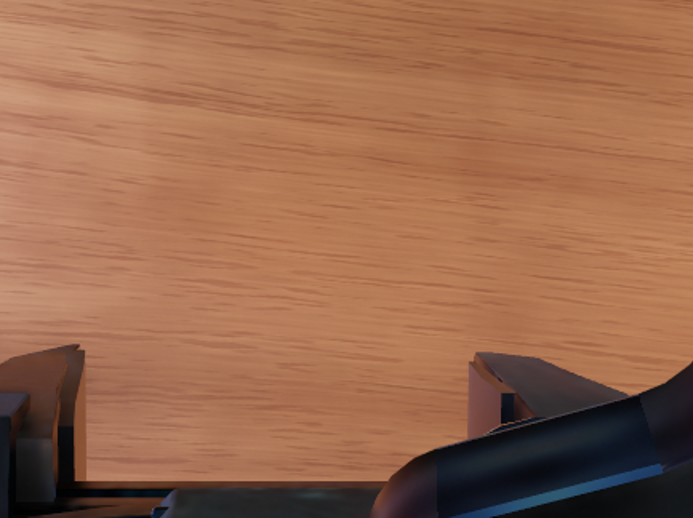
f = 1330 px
- depth reading for the point at (549,330) (millimetres): 259
- lateral correction for the point at (549,330): right
- the point at (200,130) distance from fingertips (millimetres): 79
- the point at (549,330) up/down offset (gripper frame) (millimetres; use signs: + is up): +3
